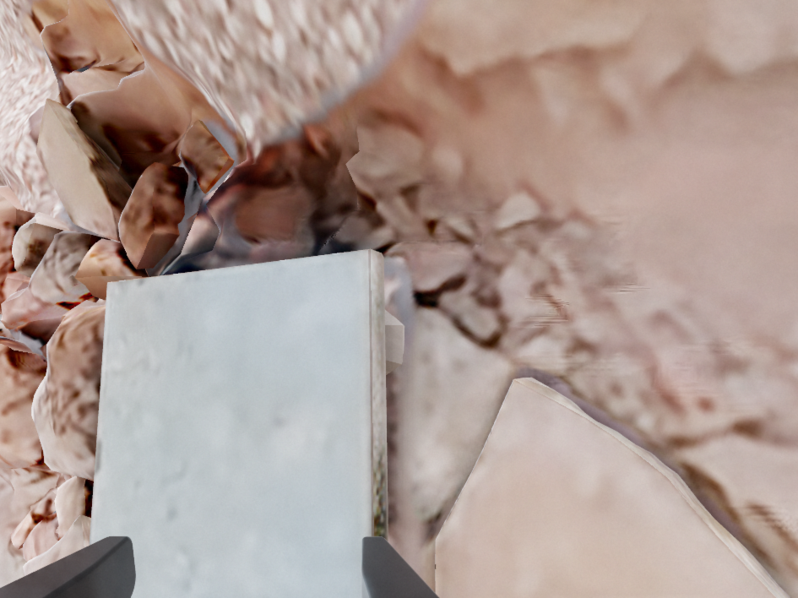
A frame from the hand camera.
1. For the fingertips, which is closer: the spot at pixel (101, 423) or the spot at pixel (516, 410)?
Nearer: the spot at pixel (516, 410)
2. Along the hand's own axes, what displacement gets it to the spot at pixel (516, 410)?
The fingertips will meet the spot at pixel (516, 410) after a gripper-frame move of 54 mm right, 15 mm up and 27 mm forward.
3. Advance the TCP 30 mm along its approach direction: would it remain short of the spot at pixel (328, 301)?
Yes
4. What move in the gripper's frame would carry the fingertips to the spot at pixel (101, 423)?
Using the gripper's own axes, the move from the fingertips to the spot at pixel (101, 423) is 62 mm left, 17 mm down and 81 mm forward.
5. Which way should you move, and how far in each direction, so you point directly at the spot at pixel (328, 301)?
12 mm right and 33 mm up should do it.
